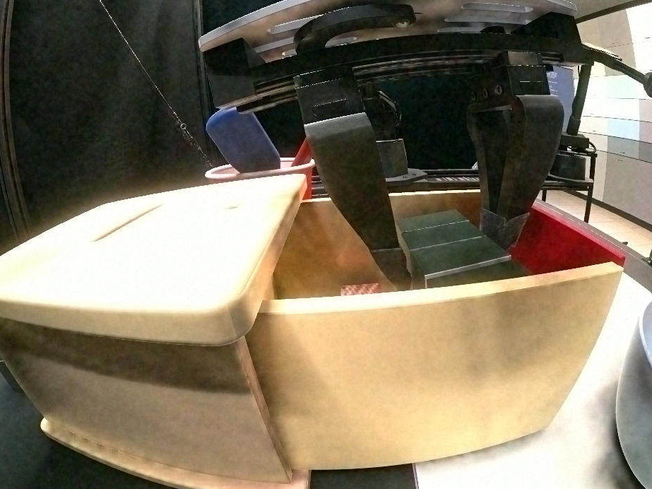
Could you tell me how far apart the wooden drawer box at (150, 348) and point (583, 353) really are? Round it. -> 0.14 m
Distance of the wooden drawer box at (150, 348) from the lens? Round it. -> 0.06 m
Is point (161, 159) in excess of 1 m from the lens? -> No
